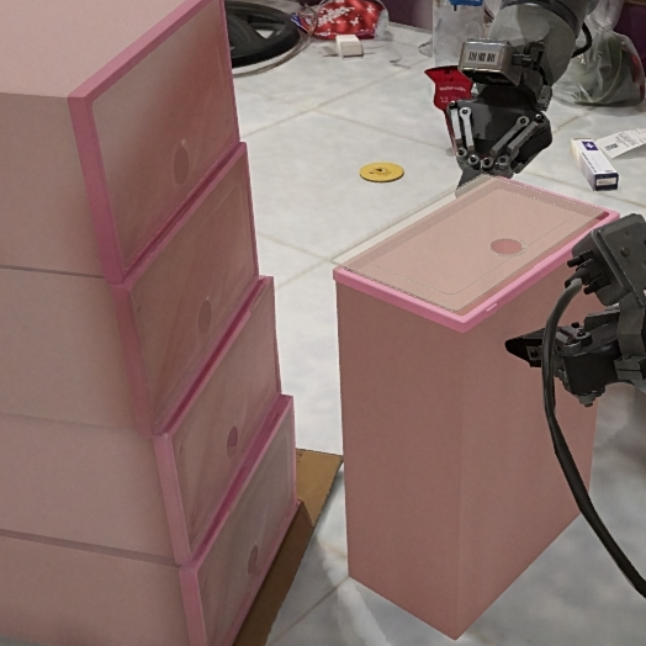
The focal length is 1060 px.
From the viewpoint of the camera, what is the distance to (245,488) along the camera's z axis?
2.708 ft

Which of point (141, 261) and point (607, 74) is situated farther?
point (607, 74)

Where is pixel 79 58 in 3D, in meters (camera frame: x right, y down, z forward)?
(-0.138, -0.151, 0.617)

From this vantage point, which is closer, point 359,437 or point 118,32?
point 118,32

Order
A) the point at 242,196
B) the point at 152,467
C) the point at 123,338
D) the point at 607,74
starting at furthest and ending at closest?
the point at 607,74
the point at 242,196
the point at 152,467
the point at 123,338

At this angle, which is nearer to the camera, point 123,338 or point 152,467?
point 123,338

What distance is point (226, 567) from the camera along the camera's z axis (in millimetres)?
812

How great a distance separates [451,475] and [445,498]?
2.5 centimetres

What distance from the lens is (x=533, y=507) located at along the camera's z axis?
86.1 centimetres

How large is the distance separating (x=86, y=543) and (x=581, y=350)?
0.386 m

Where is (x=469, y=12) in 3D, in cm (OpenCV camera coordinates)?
(24.5, -51.8, 176.1)

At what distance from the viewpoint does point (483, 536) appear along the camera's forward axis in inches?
31.81

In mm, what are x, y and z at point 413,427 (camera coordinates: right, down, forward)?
(65, 75, 757)

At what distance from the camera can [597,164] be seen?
154.0 centimetres

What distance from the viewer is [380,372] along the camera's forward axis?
757 mm

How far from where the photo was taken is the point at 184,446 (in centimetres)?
72.5

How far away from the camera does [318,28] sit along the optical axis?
7.154 ft

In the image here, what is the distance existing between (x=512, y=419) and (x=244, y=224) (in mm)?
248

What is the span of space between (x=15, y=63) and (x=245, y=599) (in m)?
0.462

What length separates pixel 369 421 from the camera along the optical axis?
790mm

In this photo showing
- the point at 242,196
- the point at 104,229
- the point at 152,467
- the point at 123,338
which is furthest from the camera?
the point at 242,196

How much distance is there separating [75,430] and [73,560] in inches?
4.78

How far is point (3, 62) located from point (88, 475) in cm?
27.8
